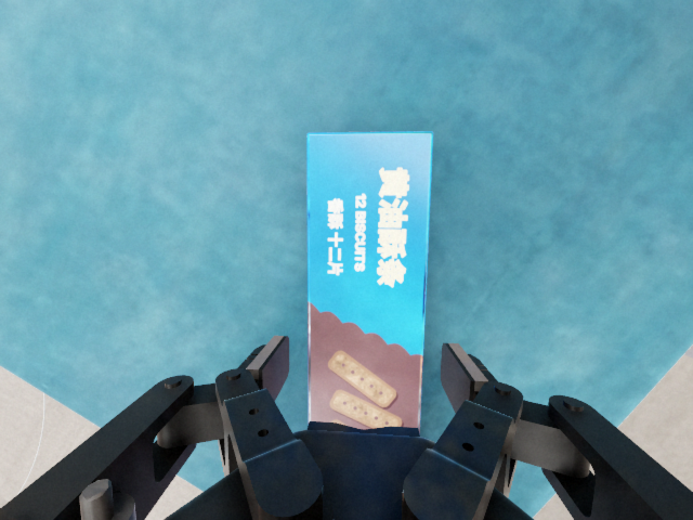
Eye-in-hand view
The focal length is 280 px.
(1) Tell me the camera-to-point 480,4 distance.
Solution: roughly 151 millimeters
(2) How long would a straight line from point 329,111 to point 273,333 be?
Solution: roughly 141 millimeters
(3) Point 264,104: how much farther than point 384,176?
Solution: roughly 46 millimeters
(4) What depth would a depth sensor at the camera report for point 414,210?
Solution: roughly 120 millimeters
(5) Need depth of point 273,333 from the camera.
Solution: roughly 182 millimeters
